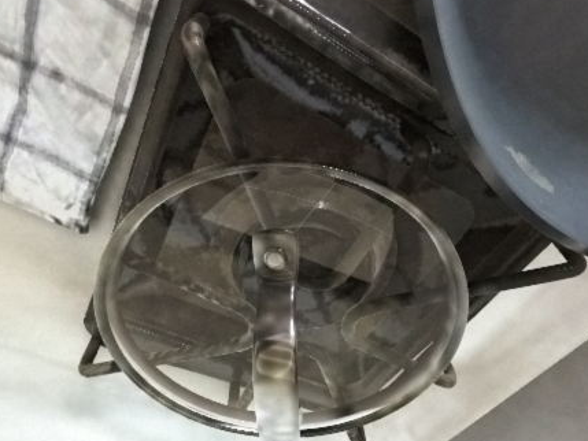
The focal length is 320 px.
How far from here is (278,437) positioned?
11.9cm

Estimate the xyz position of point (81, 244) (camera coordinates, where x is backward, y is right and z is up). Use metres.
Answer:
(-0.183, -0.121, -0.013)

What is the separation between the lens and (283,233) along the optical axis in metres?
0.114

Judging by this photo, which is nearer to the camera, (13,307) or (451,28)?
(451,28)

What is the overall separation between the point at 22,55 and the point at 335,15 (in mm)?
133

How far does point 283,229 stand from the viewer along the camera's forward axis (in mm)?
115

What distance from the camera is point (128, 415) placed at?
0.791 ft

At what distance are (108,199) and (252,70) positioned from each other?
101 millimetres

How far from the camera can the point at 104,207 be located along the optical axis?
174mm

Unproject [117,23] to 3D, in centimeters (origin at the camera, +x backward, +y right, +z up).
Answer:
(-12.5, -6.9, 7.7)

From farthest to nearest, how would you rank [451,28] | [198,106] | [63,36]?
[198,106]
[63,36]
[451,28]

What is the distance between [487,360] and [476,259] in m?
0.080

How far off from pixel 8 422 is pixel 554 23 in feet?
1.153

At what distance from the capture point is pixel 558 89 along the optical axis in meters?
0.105

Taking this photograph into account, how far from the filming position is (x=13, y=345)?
22.4 centimetres

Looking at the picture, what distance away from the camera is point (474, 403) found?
0.234m

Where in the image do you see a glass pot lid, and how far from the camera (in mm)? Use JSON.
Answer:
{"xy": [336, 304], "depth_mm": 130}

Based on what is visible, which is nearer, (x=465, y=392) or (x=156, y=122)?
(x=156, y=122)
